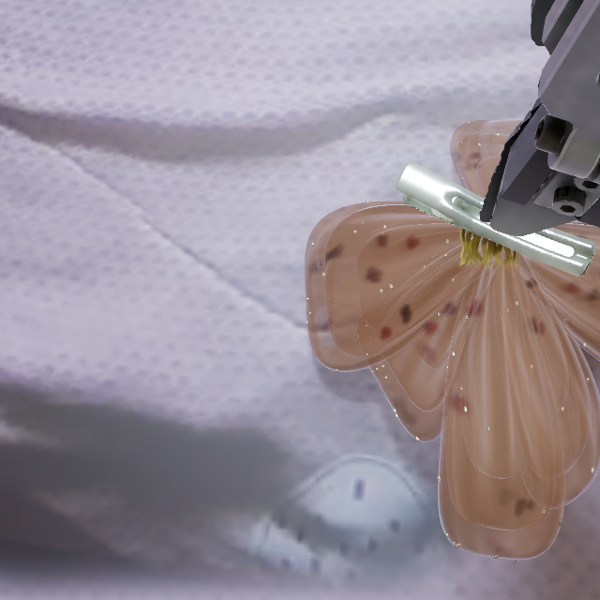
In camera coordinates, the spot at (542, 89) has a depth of 14.7 centimeters.
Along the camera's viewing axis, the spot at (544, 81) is 14.6 centimeters out.
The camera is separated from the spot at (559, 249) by 25.0 centimeters.
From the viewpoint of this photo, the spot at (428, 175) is 26.2 centimeters away.
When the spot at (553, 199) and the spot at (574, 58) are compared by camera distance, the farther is the spot at (553, 199).
